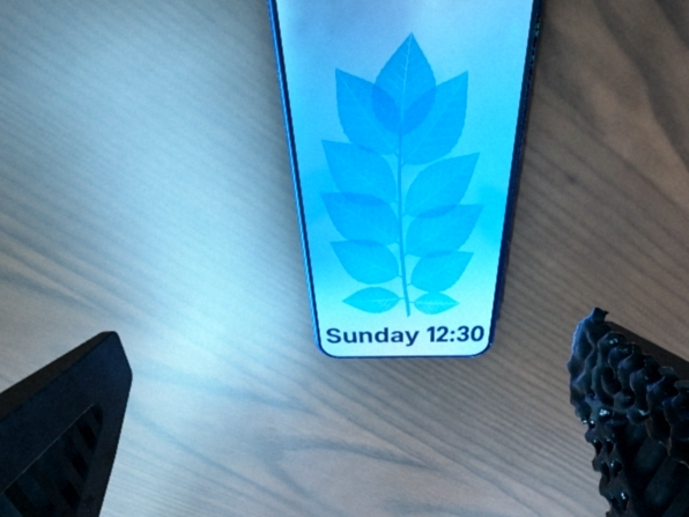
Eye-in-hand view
Q: When you look at this picture and think about how far things are from the camera, which would you say is nearer, the spot at x=357, y=374 or the phone located at x=398, y=235? Return JSON.
A: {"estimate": "phone located at x=398, y=235"}
Q: So how far away from us is the spot at x=187, y=381 in this picture? I need it in mm. Return JSON.
A: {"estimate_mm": 235}
Q: What's the distance to the spot at x=286, y=226 from the camera position? I need it in mm. Return JSON.
A: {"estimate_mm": 185}
Q: Distance of the spot at x=315, y=481 from camera < 500 millimeters? Return JSON.
A: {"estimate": true}
Q: Where along the depth axis is the spot at x=200, y=324, counting from the camera? I need it in mm. Return JSON.
A: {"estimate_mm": 214}
